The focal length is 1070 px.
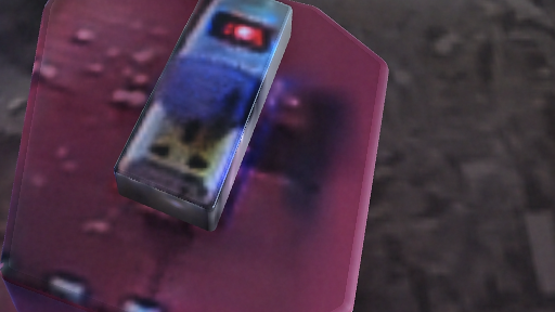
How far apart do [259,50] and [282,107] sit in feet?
0.108

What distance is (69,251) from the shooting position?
20.10 inches

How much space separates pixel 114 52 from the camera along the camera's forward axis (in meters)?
0.572

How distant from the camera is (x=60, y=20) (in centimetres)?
58.2

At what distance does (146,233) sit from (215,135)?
0.057 m

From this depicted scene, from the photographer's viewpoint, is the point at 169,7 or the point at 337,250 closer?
the point at 337,250

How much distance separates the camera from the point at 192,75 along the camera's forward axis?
53.7cm

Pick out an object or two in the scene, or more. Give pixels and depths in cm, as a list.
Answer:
- small rectangular box [214,67]: 54.0 cm

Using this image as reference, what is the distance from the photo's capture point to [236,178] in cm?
53.5

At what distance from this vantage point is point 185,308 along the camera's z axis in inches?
19.60

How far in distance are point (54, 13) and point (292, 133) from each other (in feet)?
0.489

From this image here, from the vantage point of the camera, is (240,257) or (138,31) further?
(138,31)

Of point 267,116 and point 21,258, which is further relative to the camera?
point 267,116

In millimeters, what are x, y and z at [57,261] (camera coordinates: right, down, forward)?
(-104, 50, 508)

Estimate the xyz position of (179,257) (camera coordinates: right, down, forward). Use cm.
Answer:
(-4.7, 4.8, 51.1)

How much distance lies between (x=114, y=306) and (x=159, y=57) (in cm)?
14.3

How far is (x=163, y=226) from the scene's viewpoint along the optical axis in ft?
1.704

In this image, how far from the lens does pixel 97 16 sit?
1.917 feet
